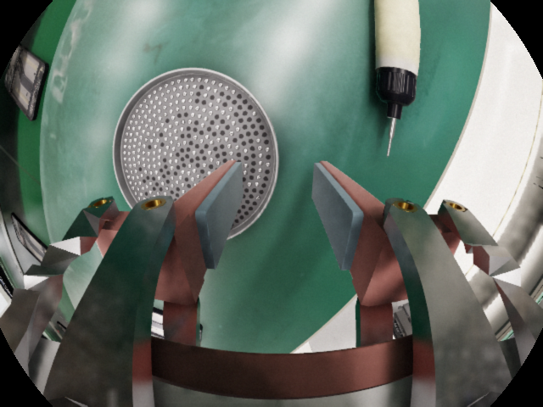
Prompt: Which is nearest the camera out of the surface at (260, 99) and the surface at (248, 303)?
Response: Measured from the camera, the closer of the surface at (260, 99) and the surface at (248, 303) is the surface at (260, 99).

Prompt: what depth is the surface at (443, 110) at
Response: The range from the camera to the surface at (443, 110) is 4.4 inches.

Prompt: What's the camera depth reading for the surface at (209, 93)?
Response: The surface at (209, 93) sits 4.1 inches from the camera.

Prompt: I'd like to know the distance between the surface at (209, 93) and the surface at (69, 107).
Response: The segment joining the surface at (209, 93) and the surface at (69, 107) has a length of 6.0 inches.

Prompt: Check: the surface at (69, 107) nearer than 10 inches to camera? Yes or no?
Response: yes

